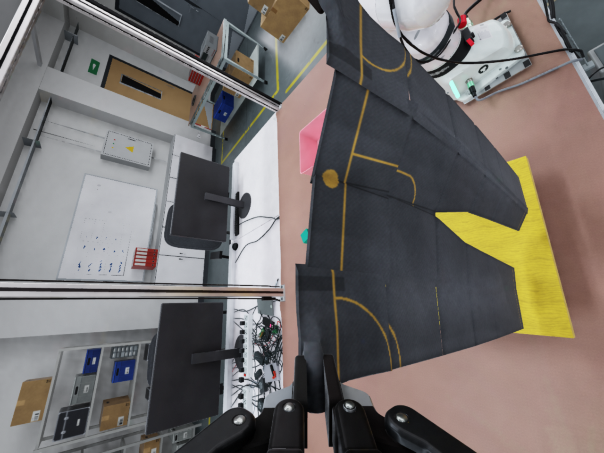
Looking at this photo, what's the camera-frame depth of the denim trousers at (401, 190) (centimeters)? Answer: 23.7 cm
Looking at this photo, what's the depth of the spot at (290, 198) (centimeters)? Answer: 140.2 cm
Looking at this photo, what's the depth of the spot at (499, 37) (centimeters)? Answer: 61.8 cm
